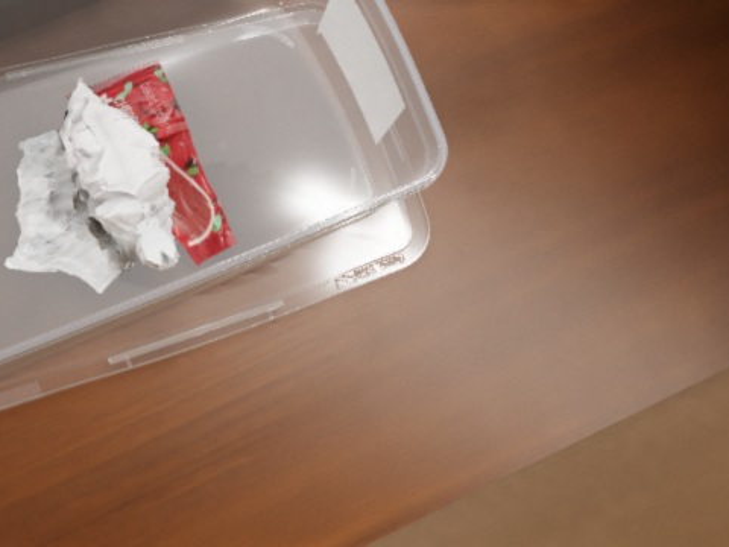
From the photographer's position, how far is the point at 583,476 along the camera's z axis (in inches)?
15.97

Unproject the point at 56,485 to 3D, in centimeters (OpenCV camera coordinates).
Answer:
(-17.1, 11.8, 44.2)

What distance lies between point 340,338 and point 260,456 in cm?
8.6

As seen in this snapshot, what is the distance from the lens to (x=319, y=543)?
1.507 ft

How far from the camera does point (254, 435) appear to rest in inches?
18.35

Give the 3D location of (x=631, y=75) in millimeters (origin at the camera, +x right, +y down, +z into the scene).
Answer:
(201, -150, 570)

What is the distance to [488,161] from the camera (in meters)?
0.53

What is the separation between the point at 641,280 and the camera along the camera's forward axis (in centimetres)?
53.5

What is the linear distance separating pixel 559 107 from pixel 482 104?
6.0 centimetres

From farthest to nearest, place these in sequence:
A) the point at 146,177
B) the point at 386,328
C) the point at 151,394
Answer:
1. the point at 386,328
2. the point at 151,394
3. the point at 146,177

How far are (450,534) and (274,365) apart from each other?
0.485 ft

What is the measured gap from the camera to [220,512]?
453mm

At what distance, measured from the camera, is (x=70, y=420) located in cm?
45.0

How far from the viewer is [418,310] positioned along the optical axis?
501mm

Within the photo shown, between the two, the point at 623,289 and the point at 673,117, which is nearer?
the point at 623,289

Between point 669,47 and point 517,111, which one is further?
point 669,47

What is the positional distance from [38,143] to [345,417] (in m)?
0.24

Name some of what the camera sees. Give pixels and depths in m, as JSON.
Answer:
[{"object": "white crumpled tissue", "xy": [97, 158], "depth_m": 0.419}]
